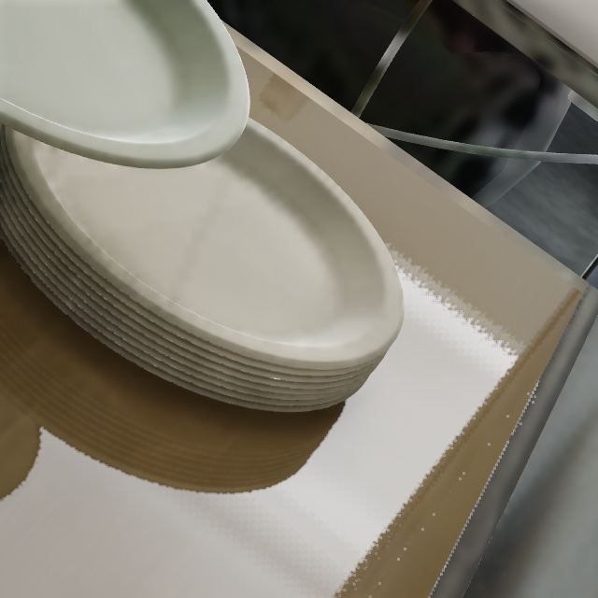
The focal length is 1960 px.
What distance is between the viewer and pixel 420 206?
1208 millimetres

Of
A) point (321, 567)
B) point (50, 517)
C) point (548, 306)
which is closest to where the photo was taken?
point (50, 517)

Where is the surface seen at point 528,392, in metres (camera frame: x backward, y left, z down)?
(-1.099, -0.128, 0.053)

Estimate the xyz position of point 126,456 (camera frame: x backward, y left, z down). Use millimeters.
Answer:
(-866, 76, 69)

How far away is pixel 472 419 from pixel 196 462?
0.686 ft

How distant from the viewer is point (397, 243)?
1.154 metres

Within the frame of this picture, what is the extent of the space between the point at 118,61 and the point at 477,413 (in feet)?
0.937

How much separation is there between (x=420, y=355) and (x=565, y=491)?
11.6 centimetres

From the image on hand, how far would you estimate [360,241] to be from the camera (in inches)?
40.81

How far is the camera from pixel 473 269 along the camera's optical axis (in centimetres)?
117.9

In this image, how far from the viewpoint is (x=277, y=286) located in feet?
3.232

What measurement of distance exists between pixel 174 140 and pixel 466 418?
269 millimetres

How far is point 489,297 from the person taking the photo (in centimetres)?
116.2

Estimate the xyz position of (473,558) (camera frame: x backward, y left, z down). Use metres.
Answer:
(-0.946, -0.084, 0.125)

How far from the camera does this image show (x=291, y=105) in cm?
122.2

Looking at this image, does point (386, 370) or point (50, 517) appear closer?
point (50, 517)

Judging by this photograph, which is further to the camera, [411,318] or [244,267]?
[411,318]

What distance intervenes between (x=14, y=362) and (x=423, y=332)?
29.0 cm

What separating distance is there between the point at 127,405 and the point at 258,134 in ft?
0.743

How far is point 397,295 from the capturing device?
1.006 meters

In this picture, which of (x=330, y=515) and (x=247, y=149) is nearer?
(x=330, y=515)

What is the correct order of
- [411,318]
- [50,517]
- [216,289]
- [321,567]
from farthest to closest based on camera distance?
[411,318] > [216,289] > [321,567] > [50,517]

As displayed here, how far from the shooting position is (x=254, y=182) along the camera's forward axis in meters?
1.054
